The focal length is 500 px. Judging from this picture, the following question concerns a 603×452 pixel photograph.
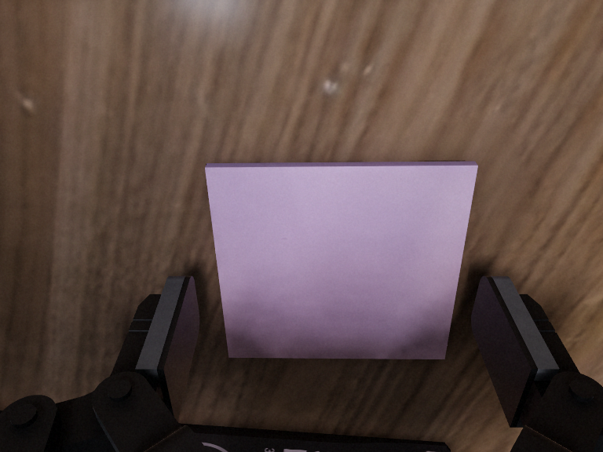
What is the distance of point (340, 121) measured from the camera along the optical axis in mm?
136

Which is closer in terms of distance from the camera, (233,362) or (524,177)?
(524,177)

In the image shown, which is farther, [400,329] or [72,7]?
[400,329]

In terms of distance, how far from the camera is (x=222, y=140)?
0.140 meters

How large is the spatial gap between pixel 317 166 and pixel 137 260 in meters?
0.067

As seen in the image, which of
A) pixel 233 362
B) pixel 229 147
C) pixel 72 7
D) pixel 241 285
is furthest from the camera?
pixel 233 362

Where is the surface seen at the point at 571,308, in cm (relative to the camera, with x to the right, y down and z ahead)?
(9.3, 2.9, 17.4)

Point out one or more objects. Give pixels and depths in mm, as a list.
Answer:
- purple sticky note (395, 267): 159 mm

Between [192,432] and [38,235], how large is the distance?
94 mm

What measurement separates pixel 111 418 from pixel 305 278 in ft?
0.243

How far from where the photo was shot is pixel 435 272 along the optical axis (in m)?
0.161

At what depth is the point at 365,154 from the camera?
5.58 inches

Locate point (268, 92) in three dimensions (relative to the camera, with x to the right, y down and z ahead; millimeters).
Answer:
(-9, -35, 132)

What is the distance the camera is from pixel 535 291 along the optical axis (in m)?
0.170

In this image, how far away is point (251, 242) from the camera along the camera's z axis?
0.154 m

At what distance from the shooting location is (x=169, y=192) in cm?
14.9

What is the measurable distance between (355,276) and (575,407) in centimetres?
7.2

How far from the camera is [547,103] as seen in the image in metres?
0.134
